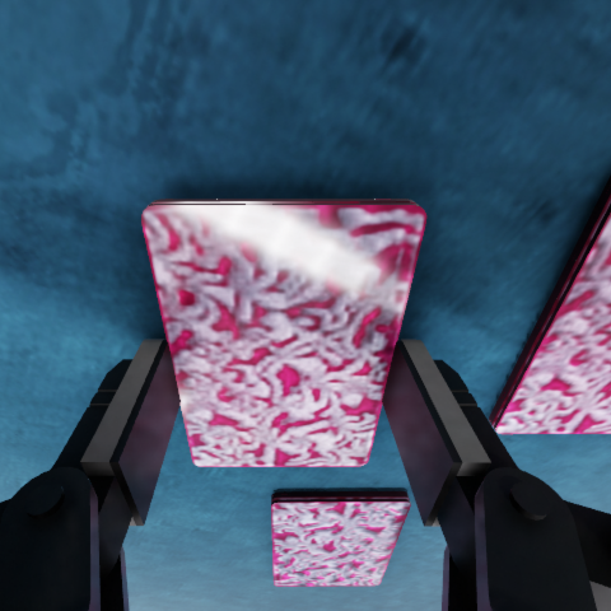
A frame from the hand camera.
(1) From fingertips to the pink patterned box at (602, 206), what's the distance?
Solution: Approximately 3.3 inches.
